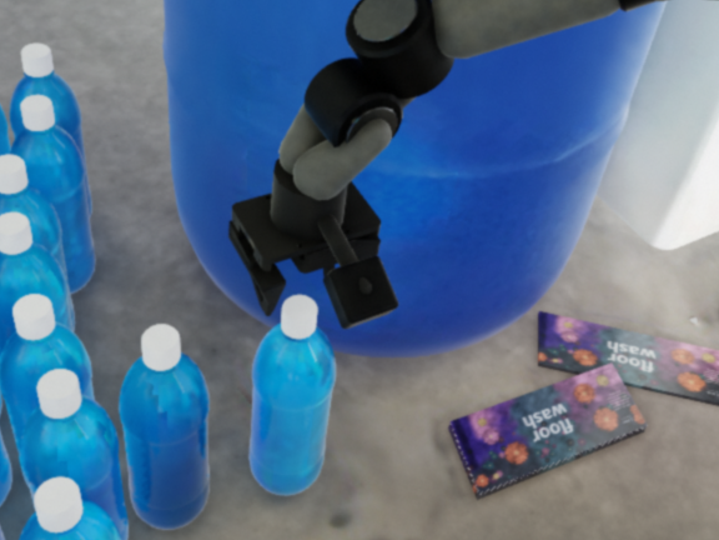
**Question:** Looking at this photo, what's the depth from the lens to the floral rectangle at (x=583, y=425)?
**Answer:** 108.2cm

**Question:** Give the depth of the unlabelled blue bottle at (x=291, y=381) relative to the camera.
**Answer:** 85.0cm

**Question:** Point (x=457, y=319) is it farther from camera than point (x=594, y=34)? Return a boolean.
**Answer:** true

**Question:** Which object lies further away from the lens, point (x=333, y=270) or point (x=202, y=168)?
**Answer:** point (x=202, y=168)

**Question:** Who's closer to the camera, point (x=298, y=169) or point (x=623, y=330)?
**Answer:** point (x=298, y=169)

